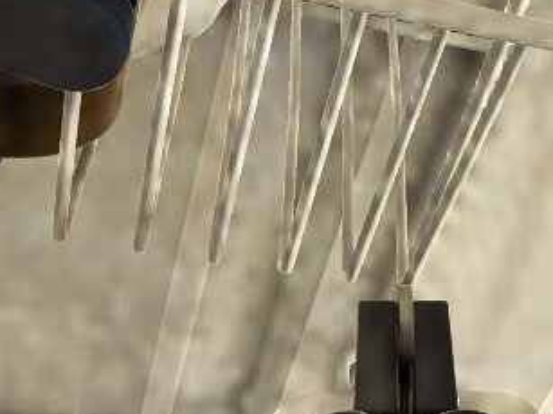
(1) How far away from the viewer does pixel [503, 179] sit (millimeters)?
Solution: 340 mm
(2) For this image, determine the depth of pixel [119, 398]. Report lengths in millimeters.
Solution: 407 mm
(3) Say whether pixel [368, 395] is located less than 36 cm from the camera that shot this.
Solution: yes
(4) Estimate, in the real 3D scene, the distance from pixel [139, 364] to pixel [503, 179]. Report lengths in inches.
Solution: 5.8 in
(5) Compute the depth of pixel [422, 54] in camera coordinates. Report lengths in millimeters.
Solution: 310 mm
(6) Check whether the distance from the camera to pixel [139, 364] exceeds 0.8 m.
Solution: no
